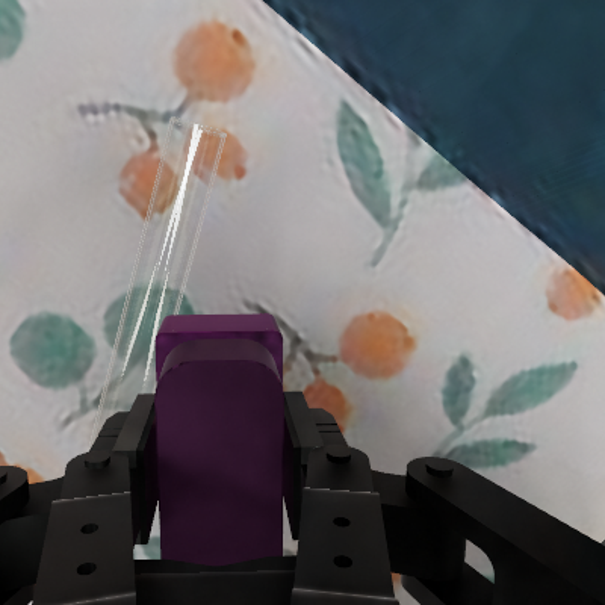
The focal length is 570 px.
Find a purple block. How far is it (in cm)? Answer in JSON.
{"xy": [197, 492], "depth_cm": 12.6}
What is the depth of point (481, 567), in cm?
24.7
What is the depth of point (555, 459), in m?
0.24
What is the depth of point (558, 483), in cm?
24.0
